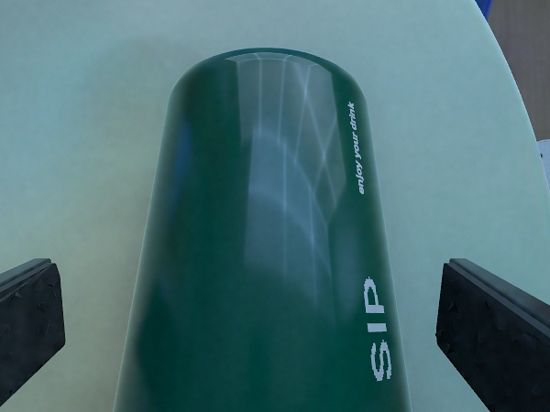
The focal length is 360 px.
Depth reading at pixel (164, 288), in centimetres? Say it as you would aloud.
eight centimetres
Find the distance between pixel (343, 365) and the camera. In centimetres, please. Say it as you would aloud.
seven centimetres
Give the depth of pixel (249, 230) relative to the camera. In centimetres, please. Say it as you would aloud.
eight centimetres
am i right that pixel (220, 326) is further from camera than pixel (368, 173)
no
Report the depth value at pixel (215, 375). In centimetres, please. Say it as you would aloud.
seven centimetres
